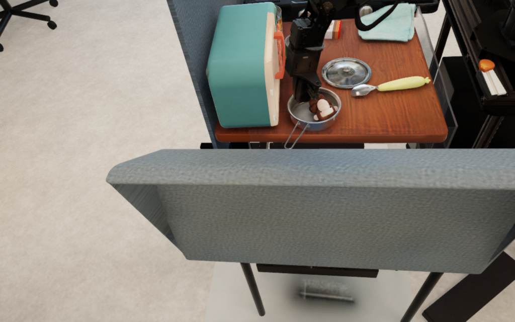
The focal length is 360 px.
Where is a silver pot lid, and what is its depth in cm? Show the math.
Location: (345, 69)
Edges: (321, 73), (371, 73)
Span in pixels = 371 - 321 = 50 px
Actual span ~ 10.0 cm
Distance = focal length * actual span / span in pixels = 360 * 10.0 / 50 = 72.0 cm
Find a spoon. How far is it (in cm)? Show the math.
Location: (391, 84)
Edges: (350, 91), (430, 79)
Span in pixels = sqrt((430 - 350)**2 + (91 - 79)**2) = 81 px
Actual span ~ 15.2 cm
Distance = focal length * actual span / span in pixels = 360 * 15.2 / 81 = 67.6 cm
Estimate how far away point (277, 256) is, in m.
0.745
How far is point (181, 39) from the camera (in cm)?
53.2
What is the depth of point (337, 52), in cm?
79.8
